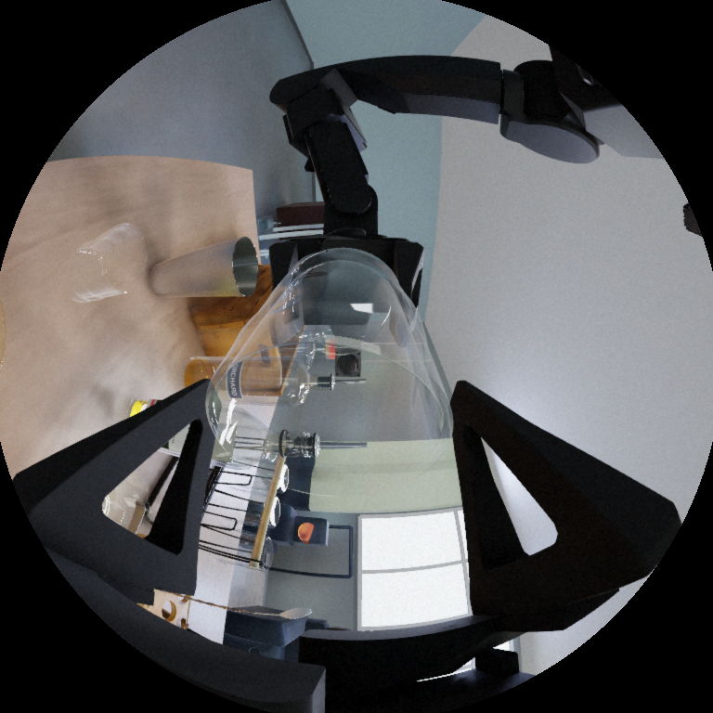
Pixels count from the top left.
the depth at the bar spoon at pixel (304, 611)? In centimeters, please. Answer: ~16.8 centimeters
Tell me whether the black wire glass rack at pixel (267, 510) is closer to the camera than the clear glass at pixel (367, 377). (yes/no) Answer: No
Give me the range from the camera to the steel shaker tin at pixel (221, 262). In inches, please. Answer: ~10.3 inches
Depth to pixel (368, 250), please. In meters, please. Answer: ~0.166 meters
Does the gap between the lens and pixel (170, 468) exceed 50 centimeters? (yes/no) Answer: No
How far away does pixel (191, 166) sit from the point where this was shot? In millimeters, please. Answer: ~306 millimeters
